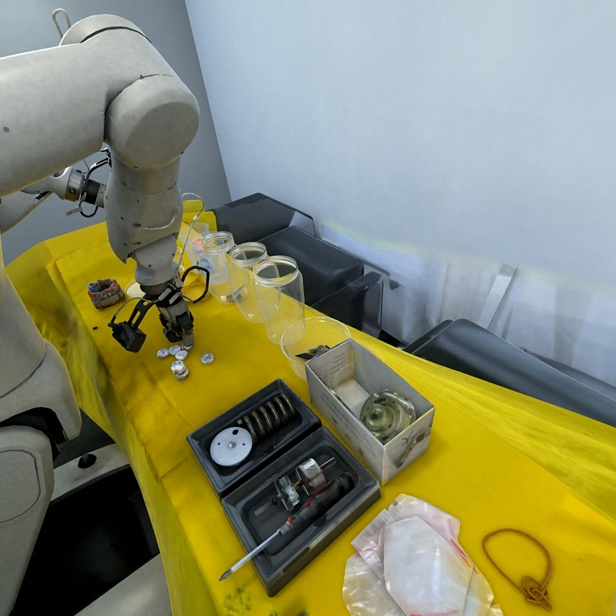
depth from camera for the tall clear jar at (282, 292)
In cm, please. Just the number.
69.2
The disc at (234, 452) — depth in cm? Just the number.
56.9
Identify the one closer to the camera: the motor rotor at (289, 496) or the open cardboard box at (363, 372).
motor rotor
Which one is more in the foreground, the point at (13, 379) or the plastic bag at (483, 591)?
plastic bag at (483, 591)
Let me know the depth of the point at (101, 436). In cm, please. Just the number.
158.7
